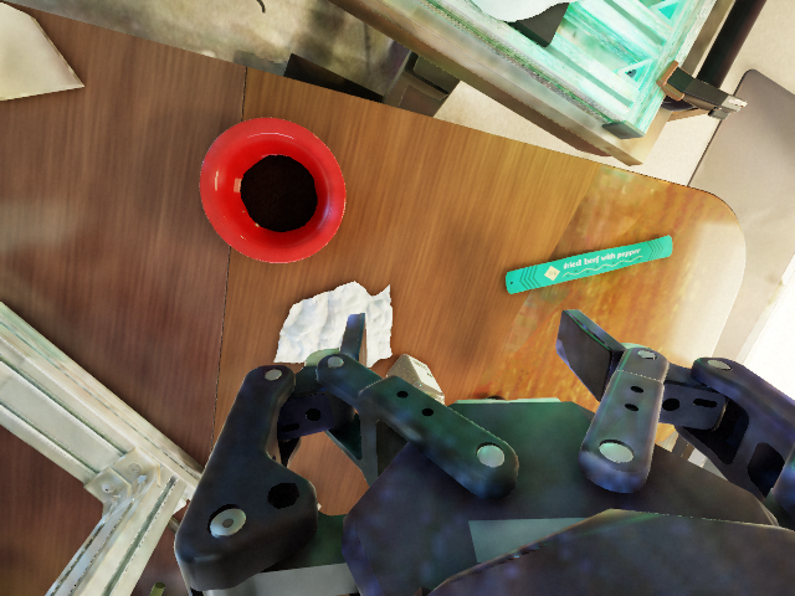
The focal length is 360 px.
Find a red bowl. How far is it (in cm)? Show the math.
Position in the image: (242, 176)
Endpoints: (200, 190), (345, 190)
Apparent span = 345 - 200 = 145 px
True span: about 14.6 cm
Depth = focal length * true span / apparent span = 360 * 14.6 / 145 = 36.2 cm
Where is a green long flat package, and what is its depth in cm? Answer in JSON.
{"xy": [513, 281], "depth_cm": 49.6}
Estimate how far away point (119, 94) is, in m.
0.37
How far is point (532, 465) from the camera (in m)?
0.08
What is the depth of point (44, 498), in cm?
46.6
